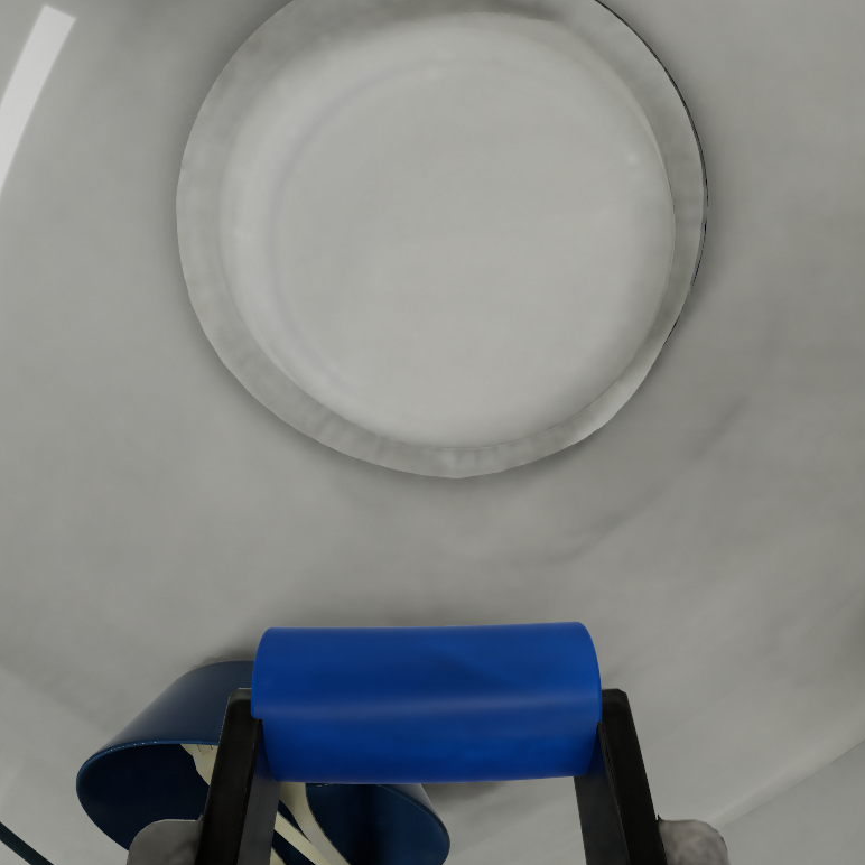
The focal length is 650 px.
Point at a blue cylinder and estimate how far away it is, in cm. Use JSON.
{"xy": [378, 708], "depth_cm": 10.4}
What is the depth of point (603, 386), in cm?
15.6
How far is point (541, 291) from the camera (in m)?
0.144
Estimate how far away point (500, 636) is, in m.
0.113
